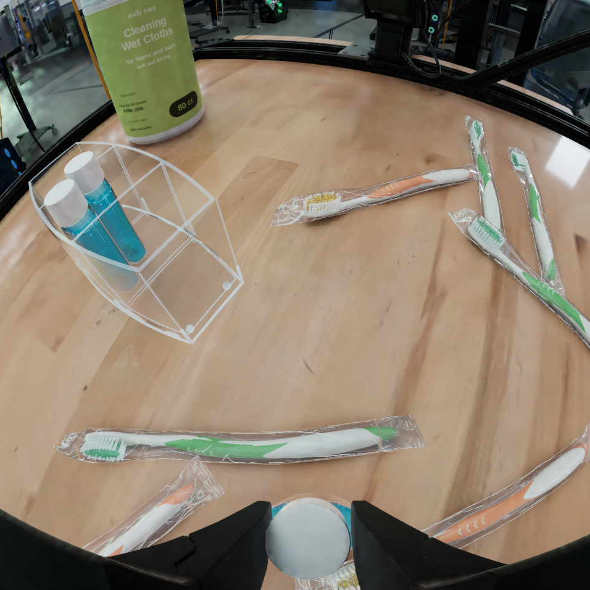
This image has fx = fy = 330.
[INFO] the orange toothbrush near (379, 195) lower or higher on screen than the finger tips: Higher.
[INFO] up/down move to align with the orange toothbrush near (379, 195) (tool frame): Up by 17 centimeters.
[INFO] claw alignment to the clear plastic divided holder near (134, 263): Left by 12 centimeters, then up by 10 centimeters.
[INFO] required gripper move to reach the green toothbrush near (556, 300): Right by 18 centimeters, then up by 8 centimeters, then forward by 11 centimeters.
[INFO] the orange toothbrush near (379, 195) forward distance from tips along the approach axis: 15 centimeters.
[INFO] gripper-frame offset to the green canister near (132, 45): Left by 18 centimeters, then up by 33 centimeters, then forward by 9 centimeters.
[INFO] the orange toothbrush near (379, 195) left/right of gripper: Right.
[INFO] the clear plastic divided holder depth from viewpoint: 19 centimeters.
